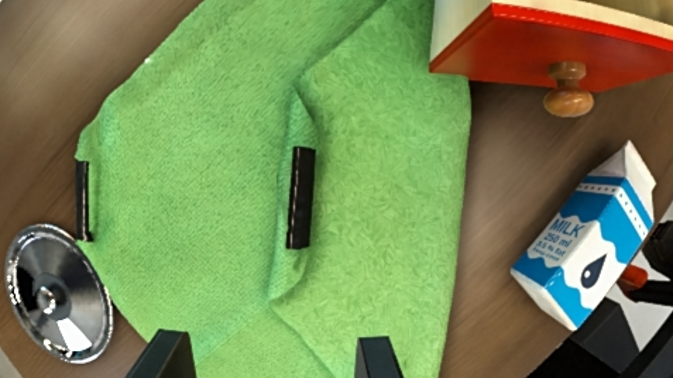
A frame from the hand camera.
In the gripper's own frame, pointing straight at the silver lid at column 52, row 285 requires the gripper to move down.
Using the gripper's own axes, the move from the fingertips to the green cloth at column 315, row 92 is 1.3 cm right, 7.5 cm up and 11.4 cm forward.
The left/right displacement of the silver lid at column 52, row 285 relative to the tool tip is 15.7 cm left.
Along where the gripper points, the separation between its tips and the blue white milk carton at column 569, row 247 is 7.0 cm.
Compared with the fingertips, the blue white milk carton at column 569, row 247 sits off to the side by 13.9 cm right.
